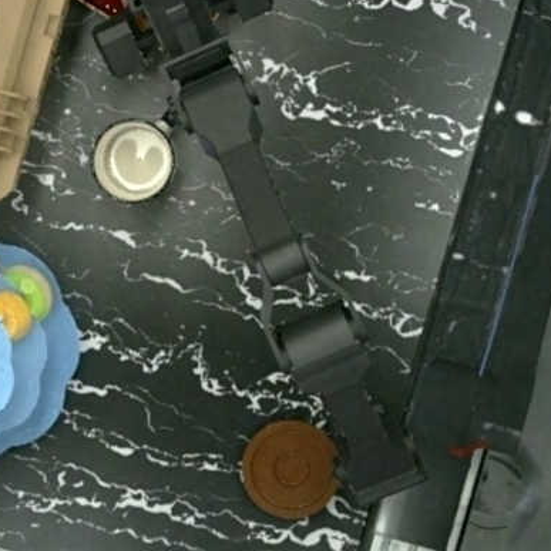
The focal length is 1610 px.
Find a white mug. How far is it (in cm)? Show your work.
Position in the image: (137, 154)
Endpoints: (127, 118), (146, 200)
Size in pixels = √((146 - 127)² + (200 - 118)²) = 84 px
Real size ≈ 9.0 cm
Depth = focal length × real size / size in pixels = 1610 × 9.0 / 84 = 172.5 cm
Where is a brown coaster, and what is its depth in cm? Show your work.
Position in the image: (285, 489)
Endpoints: (290, 418), (290, 518)
Size in pixels = 518 - 418 = 100 px
Real size ≈ 11.1 cm
Depth = focal length × real size / size in pixels = 1610 × 11.1 / 100 = 178.7 cm
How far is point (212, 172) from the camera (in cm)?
179.5
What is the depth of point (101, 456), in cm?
182.3
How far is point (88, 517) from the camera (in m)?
1.828
